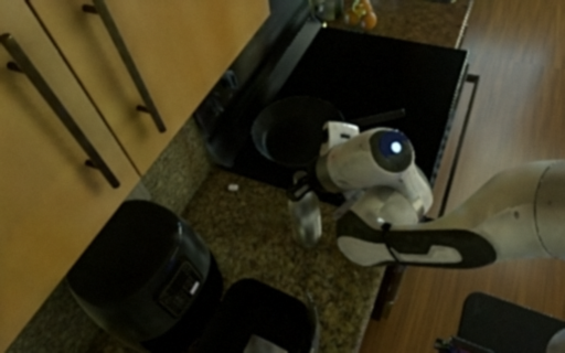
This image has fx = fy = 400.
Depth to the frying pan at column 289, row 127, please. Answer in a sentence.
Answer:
I'd say 51 inches.
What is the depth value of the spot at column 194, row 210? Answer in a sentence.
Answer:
The spot at column 194, row 210 sits about 48 inches away.
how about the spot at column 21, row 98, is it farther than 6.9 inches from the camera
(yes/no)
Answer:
Yes.
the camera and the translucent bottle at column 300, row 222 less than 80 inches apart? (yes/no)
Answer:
Yes.
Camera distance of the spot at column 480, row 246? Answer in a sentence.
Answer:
The camera is 18 inches from the spot at column 480, row 246.
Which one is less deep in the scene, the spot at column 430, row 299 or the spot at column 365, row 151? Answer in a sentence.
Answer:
I'd say the spot at column 365, row 151.
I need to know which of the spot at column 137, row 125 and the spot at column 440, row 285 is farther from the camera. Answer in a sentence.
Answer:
That's the spot at column 440, row 285.
